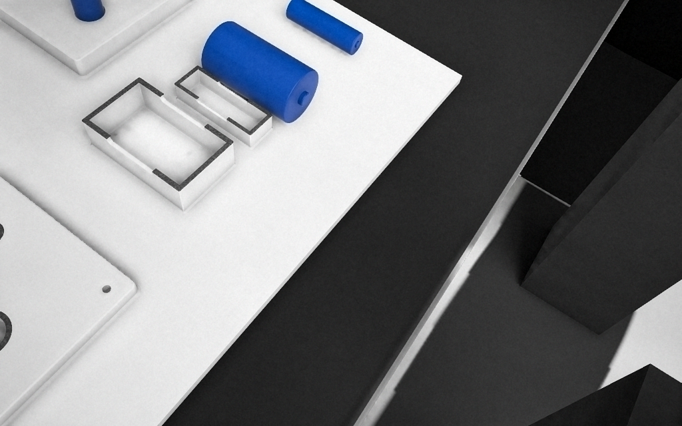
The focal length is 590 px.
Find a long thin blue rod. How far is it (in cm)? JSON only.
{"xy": [353, 39], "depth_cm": 35.5}
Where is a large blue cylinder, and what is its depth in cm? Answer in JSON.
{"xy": [254, 62], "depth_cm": 31.2}
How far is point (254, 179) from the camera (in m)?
0.312
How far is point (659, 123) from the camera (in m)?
0.663
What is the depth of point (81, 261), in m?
0.269
